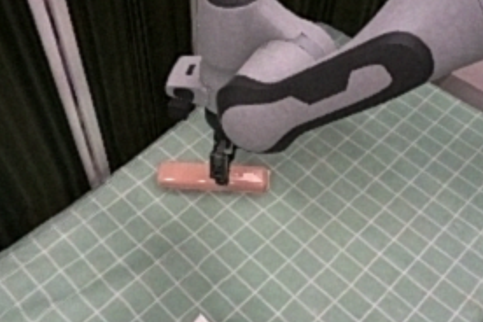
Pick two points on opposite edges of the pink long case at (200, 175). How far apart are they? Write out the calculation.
Actual size ≈ 19.1 cm
Opposite edges: (157, 173), (267, 179)
Size in the image = √((267 − 157)² + (179 − 173)²) = 110 px
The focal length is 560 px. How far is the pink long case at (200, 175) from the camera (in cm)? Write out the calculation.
Distance = focal length × actual size / size in the image = 560 × 19.1 / 110 = 97.2 cm
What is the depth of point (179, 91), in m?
0.76
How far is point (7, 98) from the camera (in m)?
0.78
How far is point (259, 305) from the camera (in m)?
0.85
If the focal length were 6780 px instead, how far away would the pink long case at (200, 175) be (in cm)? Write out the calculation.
Distance = focal length × actual size / size in the image = 6780 × 19.1 / 110 = 1177.3 cm
